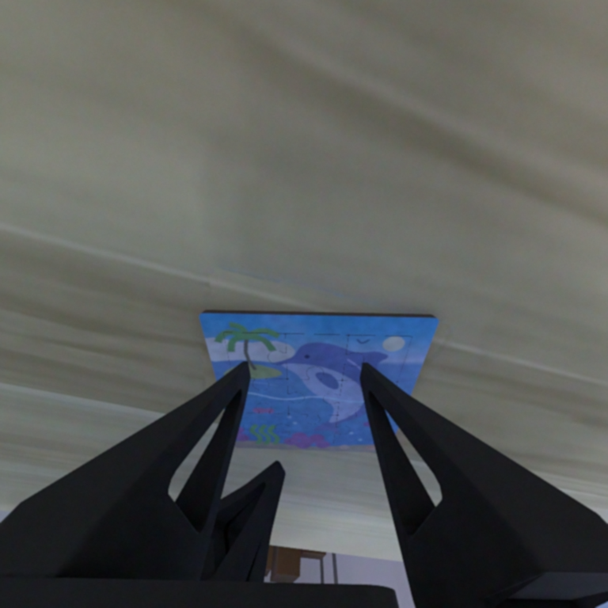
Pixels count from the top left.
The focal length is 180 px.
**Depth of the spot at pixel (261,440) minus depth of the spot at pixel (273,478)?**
about 0.9 inches

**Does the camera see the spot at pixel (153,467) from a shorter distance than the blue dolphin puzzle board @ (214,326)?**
yep

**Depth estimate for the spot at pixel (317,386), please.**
about 5.2 inches

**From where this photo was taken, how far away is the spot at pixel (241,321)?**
about 4.4 inches

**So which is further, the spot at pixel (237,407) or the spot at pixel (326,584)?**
the spot at pixel (237,407)

